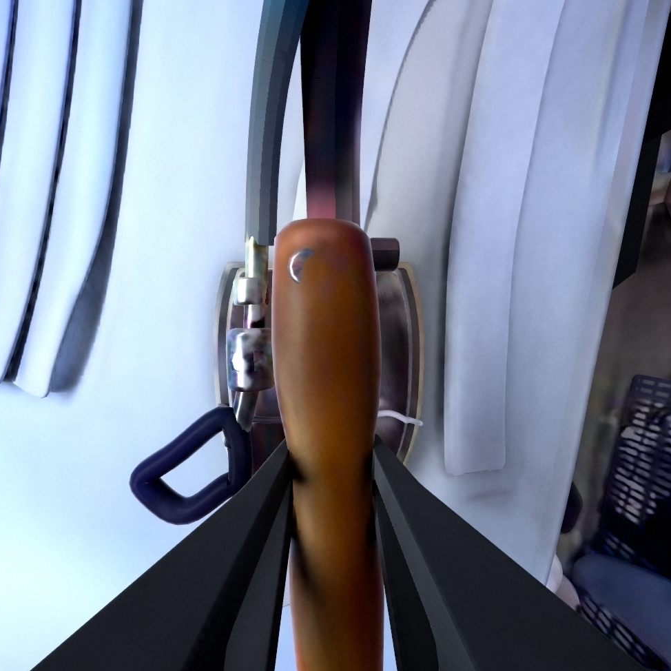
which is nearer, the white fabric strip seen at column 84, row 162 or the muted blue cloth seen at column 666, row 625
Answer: The white fabric strip sits closer.
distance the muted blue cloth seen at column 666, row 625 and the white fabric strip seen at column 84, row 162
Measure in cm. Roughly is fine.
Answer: Best guess: 157 cm.
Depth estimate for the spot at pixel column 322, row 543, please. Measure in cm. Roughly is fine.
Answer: Its depth is about 8 cm.
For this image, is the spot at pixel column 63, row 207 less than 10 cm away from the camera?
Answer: no
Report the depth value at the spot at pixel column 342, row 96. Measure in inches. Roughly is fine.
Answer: 4 in or so.
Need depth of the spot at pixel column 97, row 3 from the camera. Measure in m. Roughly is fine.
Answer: Somewhere near 0.17 m.
